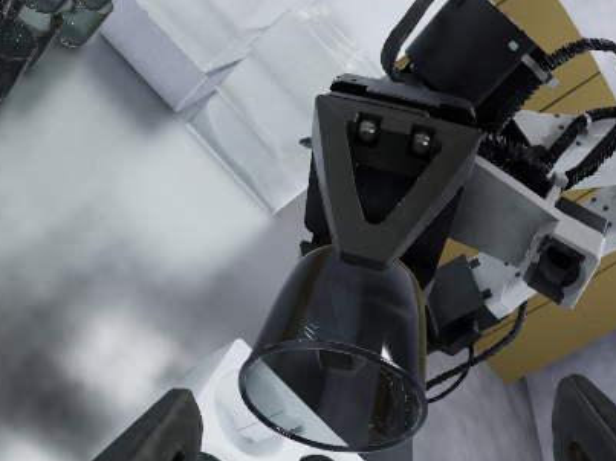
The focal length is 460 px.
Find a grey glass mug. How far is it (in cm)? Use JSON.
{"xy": [285, 382], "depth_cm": 15.4}
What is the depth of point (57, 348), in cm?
24.4
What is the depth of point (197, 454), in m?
0.101
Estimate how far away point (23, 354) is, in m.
0.224
